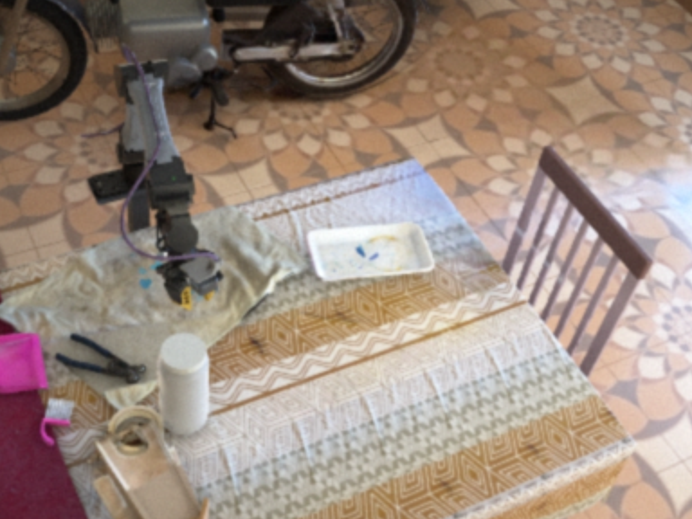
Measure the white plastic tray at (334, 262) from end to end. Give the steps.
Real span ≈ 27.3 cm
Edges: (310, 256), (428, 246)
Span in pixels = √((428 − 310)² + (256 − 246)²) = 118 px
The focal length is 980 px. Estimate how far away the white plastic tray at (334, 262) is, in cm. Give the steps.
Depth = focal length × real span / span in pixels = 980 × 27.3 / 118 = 226.7 cm
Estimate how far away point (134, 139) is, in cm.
207.7
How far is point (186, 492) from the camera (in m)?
1.70
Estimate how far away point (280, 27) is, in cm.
332.2
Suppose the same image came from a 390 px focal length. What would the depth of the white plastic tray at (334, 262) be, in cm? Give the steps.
Depth = focal length × real span / span in pixels = 390 × 27.3 / 118 = 90.2 cm
